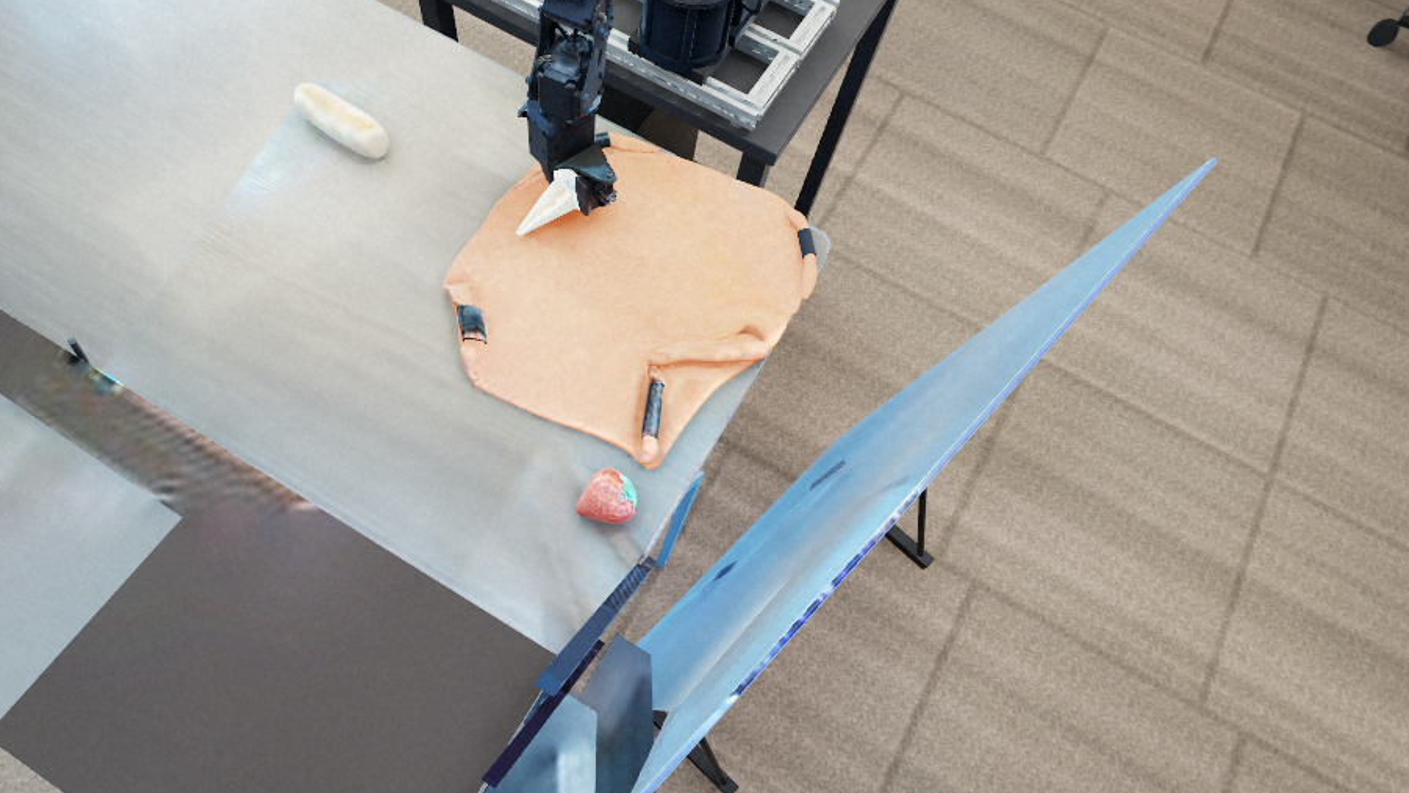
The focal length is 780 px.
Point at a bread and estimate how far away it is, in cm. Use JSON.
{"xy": [338, 113], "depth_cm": 67.2}
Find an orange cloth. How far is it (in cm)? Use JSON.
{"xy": [713, 244], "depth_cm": 68.1}
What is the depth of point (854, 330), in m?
1.560
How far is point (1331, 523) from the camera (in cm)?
147.8
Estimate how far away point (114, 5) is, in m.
0.737
